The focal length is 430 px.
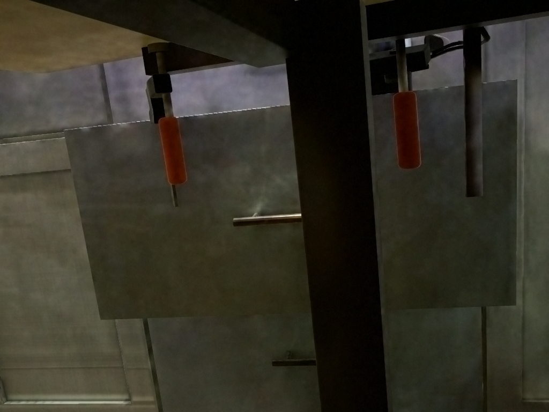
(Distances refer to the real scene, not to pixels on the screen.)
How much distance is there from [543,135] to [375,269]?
1.535ft

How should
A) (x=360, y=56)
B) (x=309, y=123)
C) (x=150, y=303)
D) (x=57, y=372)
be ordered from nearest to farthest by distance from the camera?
(x=360, y=56), (x=309, y=123), (x=150, y=303), (x=57, y=372)

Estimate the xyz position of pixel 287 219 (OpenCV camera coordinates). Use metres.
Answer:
(0.016, 0.018, 0.554)

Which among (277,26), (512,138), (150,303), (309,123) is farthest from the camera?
(150,303)

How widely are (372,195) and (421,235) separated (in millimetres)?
239

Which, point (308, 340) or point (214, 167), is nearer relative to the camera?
point (214, 167)

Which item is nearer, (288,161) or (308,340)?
(288,161)

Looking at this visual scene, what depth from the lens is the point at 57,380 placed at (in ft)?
2.91

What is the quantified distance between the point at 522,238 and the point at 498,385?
0.876ft

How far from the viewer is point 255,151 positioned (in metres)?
0.58

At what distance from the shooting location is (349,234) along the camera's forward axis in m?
0.38

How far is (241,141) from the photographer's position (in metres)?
0.58

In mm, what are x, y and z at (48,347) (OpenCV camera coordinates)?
(-460, 287, 874)

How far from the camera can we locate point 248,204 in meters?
0.60

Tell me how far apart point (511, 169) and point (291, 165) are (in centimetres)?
27.7

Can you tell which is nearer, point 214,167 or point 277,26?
point 277,26

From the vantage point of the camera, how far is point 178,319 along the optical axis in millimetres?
813

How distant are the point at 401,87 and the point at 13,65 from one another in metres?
0.42

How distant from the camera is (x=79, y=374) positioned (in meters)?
0.88

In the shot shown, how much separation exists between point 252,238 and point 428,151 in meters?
0.26

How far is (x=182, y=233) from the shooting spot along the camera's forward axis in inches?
24.36

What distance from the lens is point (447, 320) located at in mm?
740

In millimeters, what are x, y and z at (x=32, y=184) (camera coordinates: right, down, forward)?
(-452, -41, 803)
